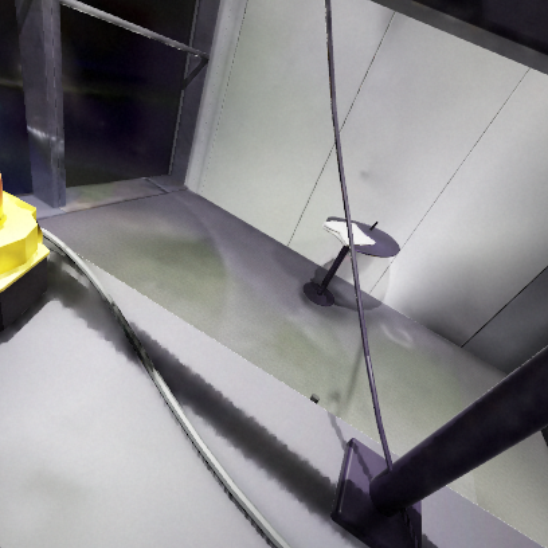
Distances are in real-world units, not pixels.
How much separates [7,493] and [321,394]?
48.12 inches

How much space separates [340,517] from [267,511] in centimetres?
4.5

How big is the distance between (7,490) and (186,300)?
129.9 cm

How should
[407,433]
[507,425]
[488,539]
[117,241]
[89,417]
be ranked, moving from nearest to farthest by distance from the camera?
[507,425]
[89,417]
[488,539]
[407,433]
[117,241]

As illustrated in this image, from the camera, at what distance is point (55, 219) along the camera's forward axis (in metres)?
1.555

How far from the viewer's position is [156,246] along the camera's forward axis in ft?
5.461

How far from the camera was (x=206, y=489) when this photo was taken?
0.175m

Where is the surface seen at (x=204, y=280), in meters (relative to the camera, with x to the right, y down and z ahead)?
(-0.364, 0.033, 1.579)

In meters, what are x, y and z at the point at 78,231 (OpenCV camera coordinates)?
(-0.987, -0.215, 1.541)

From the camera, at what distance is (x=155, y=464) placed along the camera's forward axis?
176mm

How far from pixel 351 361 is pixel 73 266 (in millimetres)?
1402

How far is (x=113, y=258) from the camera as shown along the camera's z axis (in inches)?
57.99

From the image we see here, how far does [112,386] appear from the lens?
20.3cm

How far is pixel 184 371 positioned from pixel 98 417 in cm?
6.0

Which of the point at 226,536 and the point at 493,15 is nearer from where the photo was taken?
the point at 493,15

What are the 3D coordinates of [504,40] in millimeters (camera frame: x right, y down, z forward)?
(74, -75, 88)

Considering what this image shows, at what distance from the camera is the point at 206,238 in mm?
1908

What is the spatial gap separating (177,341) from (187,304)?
119.8 cm

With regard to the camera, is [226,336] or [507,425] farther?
[226,336]

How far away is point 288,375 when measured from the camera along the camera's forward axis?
4.153 ft

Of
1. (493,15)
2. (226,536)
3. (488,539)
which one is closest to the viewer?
(493,15)

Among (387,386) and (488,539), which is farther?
(387,386)

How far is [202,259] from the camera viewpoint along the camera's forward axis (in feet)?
5.616
